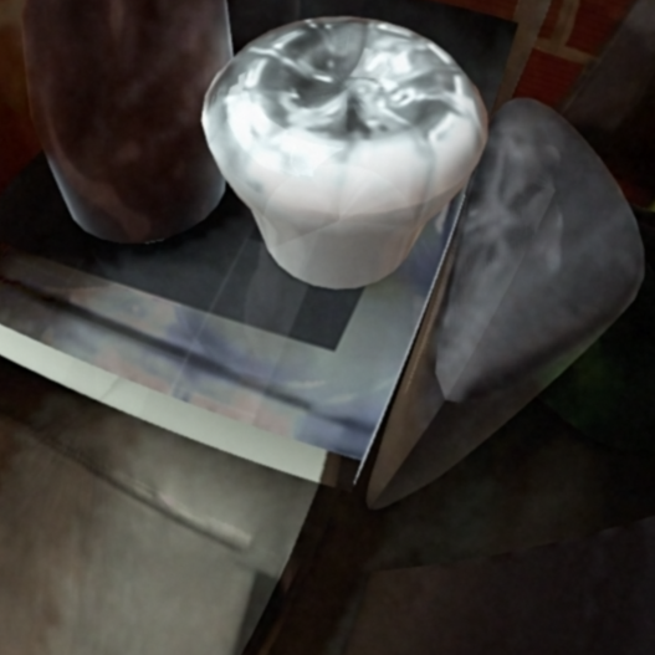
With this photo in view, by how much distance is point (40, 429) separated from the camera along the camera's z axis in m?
0.29

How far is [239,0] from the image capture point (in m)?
0.39

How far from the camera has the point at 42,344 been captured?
0.23 meters

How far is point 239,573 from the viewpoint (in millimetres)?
279

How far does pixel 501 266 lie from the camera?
0.25 m

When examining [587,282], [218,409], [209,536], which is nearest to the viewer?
[218,409]

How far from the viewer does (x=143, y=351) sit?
22.8 centimetres

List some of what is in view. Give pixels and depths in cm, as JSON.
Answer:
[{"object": "dark reddish-brown bottle", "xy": [133, 44], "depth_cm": 15.4}]

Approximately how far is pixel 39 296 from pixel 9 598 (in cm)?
19.0

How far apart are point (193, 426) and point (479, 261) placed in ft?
0.57

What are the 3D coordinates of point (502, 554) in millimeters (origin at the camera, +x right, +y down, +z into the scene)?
(67, 89, 176)

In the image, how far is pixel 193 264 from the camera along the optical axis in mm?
252

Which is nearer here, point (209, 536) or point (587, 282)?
point (587, 282)

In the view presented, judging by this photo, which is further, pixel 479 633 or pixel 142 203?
pixel 142 203

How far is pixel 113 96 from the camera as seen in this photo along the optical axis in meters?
0.17

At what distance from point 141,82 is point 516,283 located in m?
0.20

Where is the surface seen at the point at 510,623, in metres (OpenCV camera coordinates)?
(0.059, 0.098, 0.141)

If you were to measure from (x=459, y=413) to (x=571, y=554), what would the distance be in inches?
5.22
